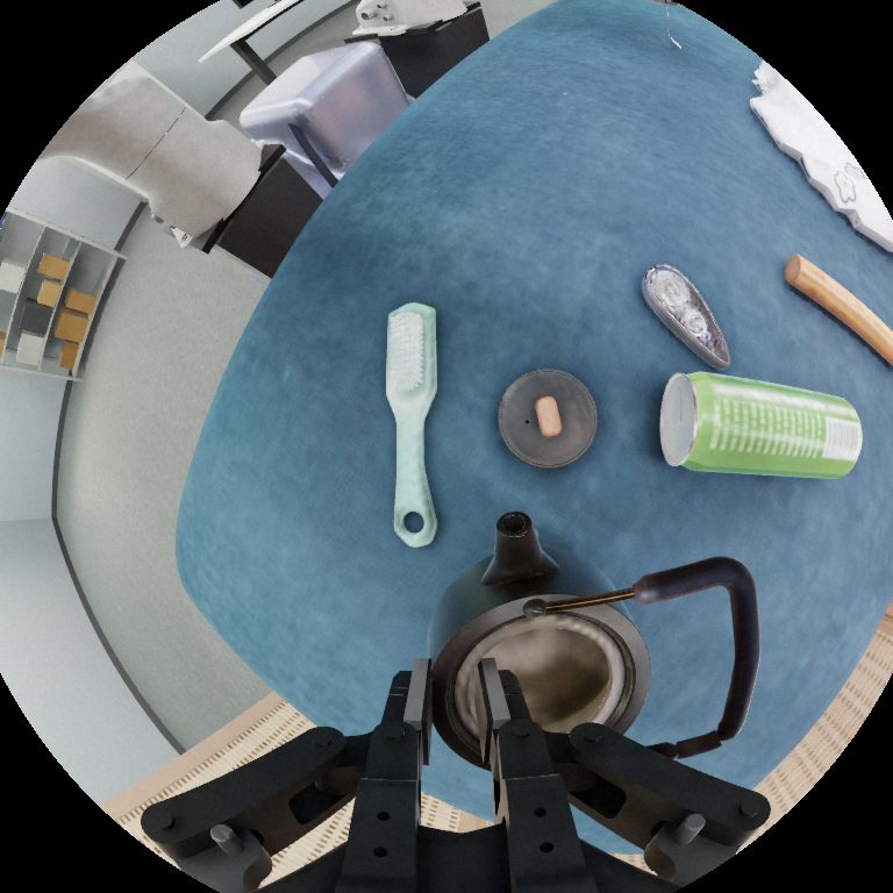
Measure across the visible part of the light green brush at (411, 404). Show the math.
Actual size ≈ 16.5 cm
Edges: (411, 303), (411, 546)
Apparent size = 546 - 303 = 243 px
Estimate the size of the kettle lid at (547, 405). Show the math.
Actual size ≈ 5.8 cm
Edges: (547, 368), (547, 468)
Apparent size = 468 - 368 = 100 px
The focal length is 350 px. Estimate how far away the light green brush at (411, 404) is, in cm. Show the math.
Distance from the camera = focal length · actual size / apparent size = 350 · 16.5 / 243 = 23.8 cm
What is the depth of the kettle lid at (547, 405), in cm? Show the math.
Distance from the camera = focal length · actual size / apparent size = 350 · 5.8 / 100 = 20.3 cm
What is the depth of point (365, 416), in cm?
23.6
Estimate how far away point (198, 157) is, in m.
0.21
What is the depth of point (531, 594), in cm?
10.0
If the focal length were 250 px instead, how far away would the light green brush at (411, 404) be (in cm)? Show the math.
Distance from the camera = focal length · actual size / apparent size = 250 · 16.5 / 243 = 17.0 cm
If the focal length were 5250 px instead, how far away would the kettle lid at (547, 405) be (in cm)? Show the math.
Distance from the camera = focal length · actual size / apparent size = 5250 · 5.8 / 100 = 304.5 cm
